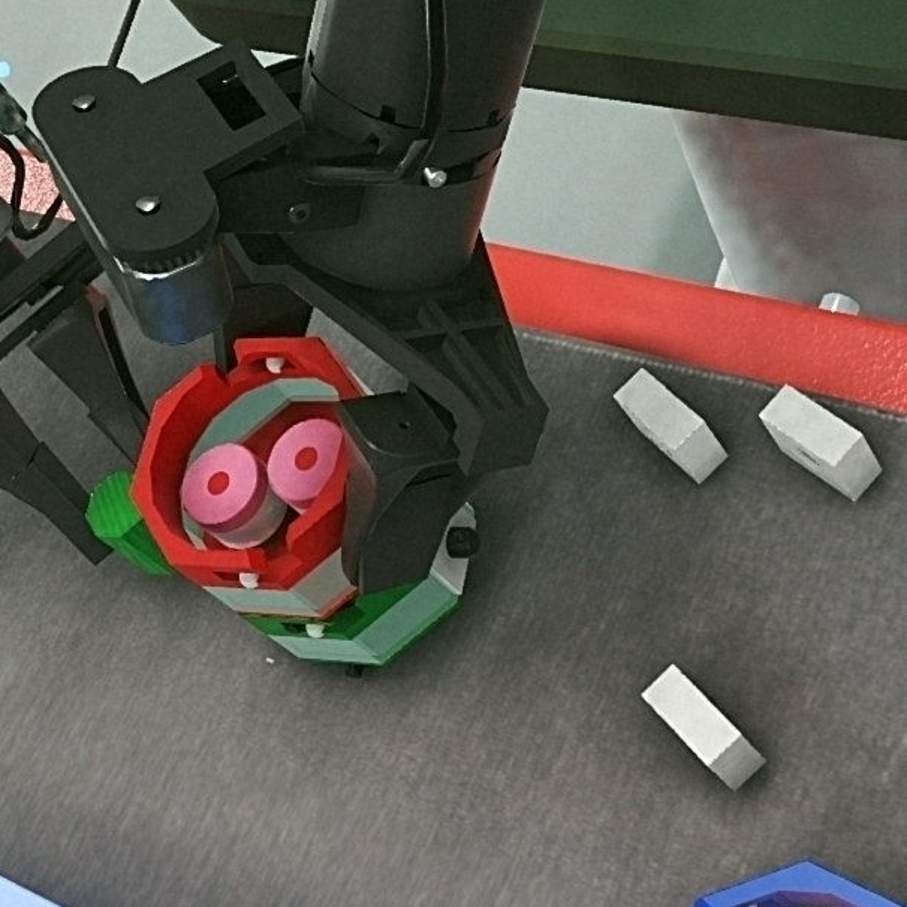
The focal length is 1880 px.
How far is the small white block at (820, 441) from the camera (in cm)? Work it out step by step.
True size ≈ 3.9 cm
Edges: (767, 405), (874, 478)
Size in pixels = √((874 - 767)² + (478 - 405)²) = 130 px
Distance = focal length · true size / size in pixels = 1880 · 3.9 / 130 = 56.4 cm
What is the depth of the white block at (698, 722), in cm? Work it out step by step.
True size ≈ 3.9 cm
Edges: (657, 680), (750, 776)
Size in pixels = √((750 - 657)² + (776 - 680)²) = 134 px
Distance = focal length · true size / size in pixels = 1880 · 3.9 / 134 = 54.7 cm
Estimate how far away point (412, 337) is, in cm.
48.9
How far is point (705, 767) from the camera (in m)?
0.554
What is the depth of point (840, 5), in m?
0.705
